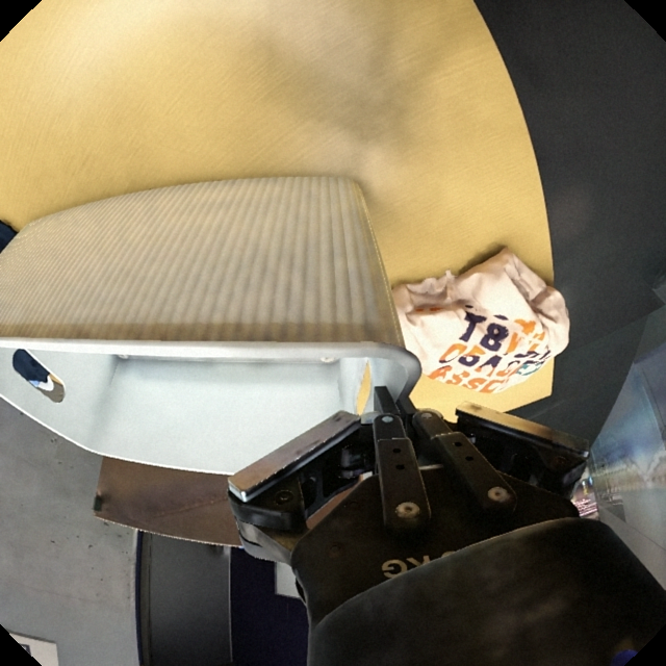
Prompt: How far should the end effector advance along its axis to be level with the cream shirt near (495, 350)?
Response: 4.8 in

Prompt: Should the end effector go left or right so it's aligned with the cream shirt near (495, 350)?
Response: right

